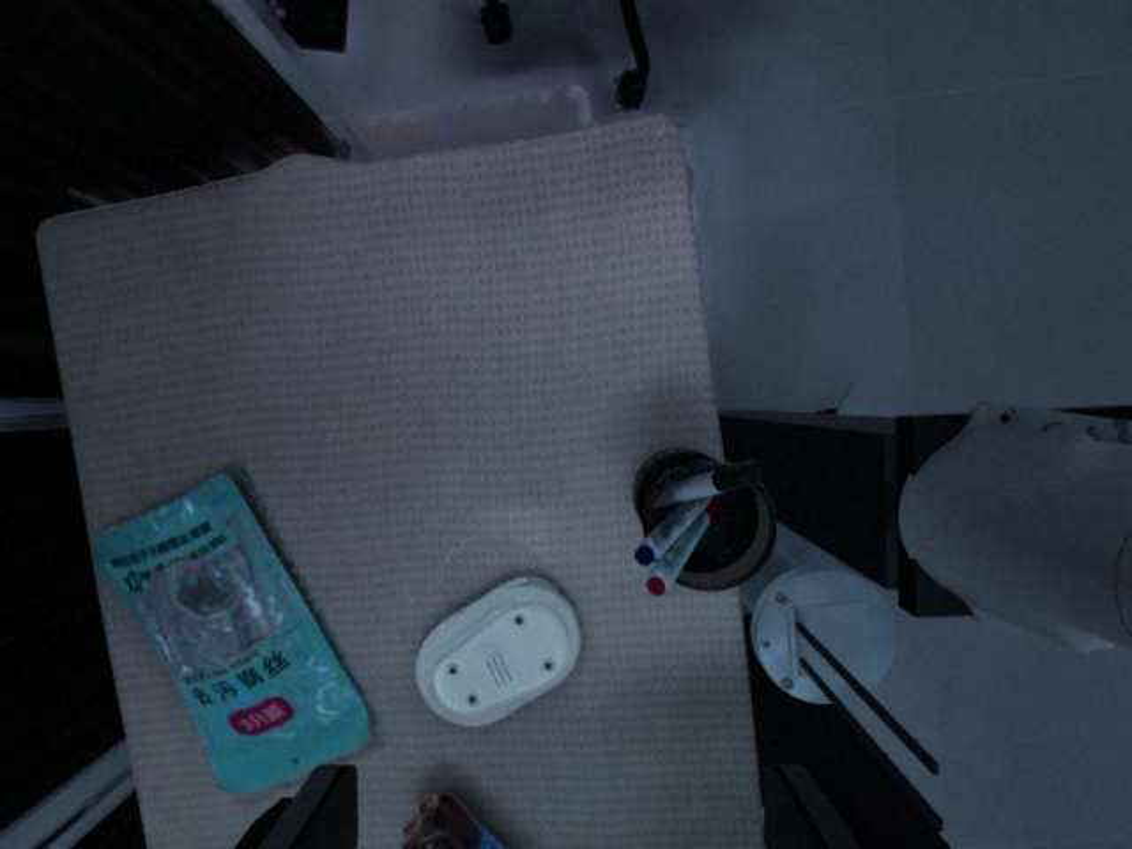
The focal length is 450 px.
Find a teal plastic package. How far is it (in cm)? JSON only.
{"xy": [257, 635], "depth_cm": 39.2}
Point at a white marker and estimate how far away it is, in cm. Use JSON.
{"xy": [687, 513], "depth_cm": 31.9}
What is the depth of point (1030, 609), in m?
0.303
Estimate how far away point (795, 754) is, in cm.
66.4
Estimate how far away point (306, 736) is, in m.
0.412
